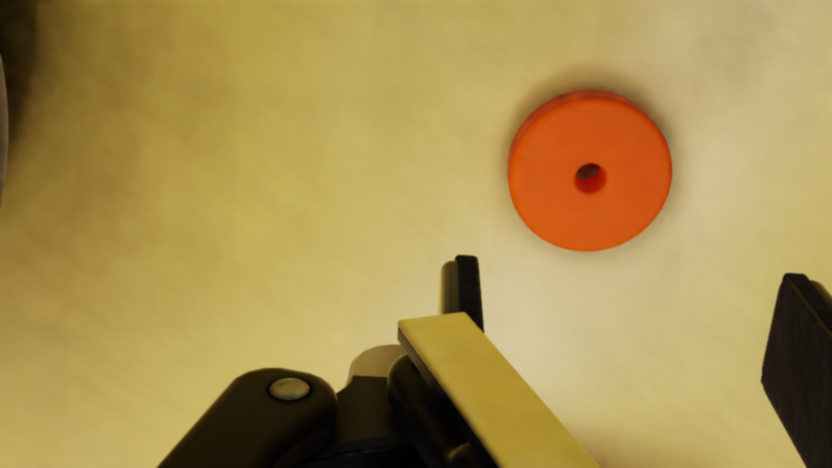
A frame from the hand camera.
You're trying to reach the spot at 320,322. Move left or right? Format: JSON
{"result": "left"}

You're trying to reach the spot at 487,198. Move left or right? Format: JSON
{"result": "left"}

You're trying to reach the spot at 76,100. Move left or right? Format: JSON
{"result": "left"}

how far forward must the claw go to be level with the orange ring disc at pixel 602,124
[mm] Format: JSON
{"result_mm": 47}

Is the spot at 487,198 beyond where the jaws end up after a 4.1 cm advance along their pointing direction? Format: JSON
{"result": true}

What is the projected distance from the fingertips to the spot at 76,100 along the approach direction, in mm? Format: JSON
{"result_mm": 59}

